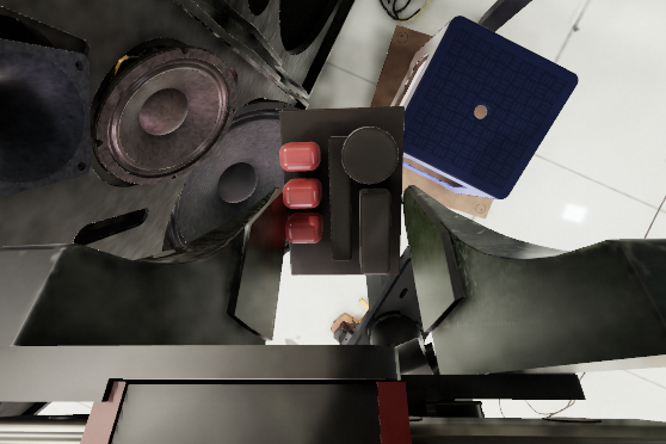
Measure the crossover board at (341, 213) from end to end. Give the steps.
Physical span ≈ 8.4 cm
Opposite edges: (341, 108), (341, 275)
Span in pixels = 275 − 108 = 167 px
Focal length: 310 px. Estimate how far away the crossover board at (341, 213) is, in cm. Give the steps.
Distance = focal length × physical span ÷ span in pixels = 310 × 8.4 ÷ 167 = 15.6 cm
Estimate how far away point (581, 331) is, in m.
0.041
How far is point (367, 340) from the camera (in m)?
0.390
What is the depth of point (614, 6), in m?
0.811
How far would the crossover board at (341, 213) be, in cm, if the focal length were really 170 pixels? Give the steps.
Distance = focal length × physical span ÷ span in pixels = 170 × 8.4 ÷ 167 = 8.6 cm
